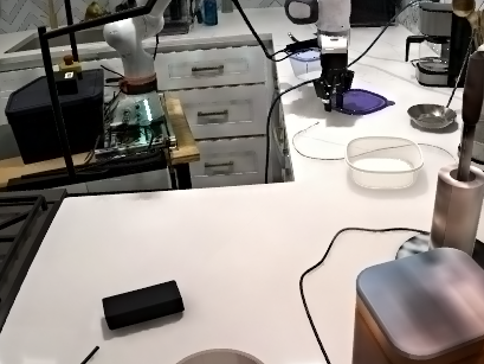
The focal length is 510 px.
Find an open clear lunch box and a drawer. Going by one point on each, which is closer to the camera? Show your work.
Open clear lunch box: at (392, 159), depth ≈ 114.9 cm
Drawer: at (207, 71), depth ≈ 230.7 cm
Compare the depths: 114.9 < 230.7
Closer to the camera: open clear lunch box
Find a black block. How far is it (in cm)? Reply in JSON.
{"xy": [167, 304], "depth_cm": 70.2}
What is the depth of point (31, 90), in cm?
161.0
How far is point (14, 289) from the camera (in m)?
0.74
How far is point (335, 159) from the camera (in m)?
1.15
